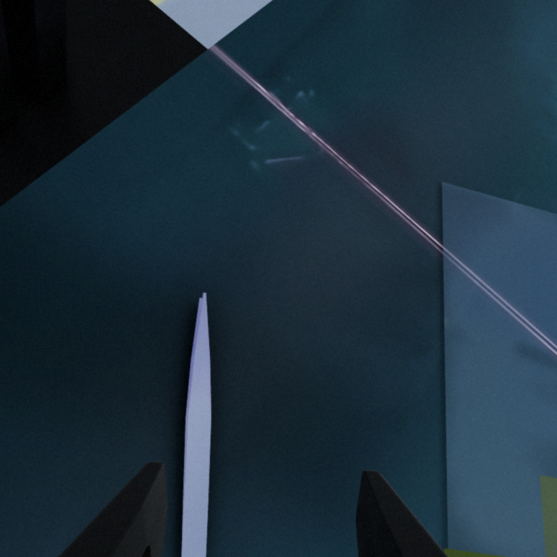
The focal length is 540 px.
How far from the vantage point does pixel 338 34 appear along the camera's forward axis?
0.972ft

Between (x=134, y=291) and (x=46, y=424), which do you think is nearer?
(x=46, y=424)

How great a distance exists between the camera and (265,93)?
26.3 centimetres

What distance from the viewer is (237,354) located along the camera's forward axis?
0.209 meters

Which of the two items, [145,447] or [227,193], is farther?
[227,193]

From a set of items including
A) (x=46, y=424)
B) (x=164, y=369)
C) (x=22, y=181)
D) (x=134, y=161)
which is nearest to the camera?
(x=46, y=424)

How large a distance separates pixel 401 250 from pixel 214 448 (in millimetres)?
127

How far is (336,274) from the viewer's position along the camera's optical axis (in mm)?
239

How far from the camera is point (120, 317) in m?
0.199

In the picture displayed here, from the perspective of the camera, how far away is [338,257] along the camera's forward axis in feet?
0.797

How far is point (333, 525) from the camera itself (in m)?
0.197

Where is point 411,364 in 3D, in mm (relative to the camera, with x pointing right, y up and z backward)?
(58, -38, -235)

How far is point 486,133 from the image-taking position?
30.8 cm

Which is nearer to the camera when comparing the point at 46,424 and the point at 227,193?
the point at 46,424

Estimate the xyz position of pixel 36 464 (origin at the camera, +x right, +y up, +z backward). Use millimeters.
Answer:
(-79, -61, -171)

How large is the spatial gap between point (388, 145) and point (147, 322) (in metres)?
0.155

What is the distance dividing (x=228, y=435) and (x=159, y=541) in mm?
96

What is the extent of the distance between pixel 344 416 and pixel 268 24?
0.653 feet

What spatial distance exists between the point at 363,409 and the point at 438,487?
44mm

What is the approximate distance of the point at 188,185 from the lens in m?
0.230

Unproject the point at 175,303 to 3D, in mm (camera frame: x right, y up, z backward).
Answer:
(-40, -10, -208)

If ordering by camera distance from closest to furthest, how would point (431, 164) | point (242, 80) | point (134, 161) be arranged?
1. point (134, 161)
2. point (242, 80)
3. point (431, 164)

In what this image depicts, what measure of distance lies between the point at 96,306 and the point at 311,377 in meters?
0.088
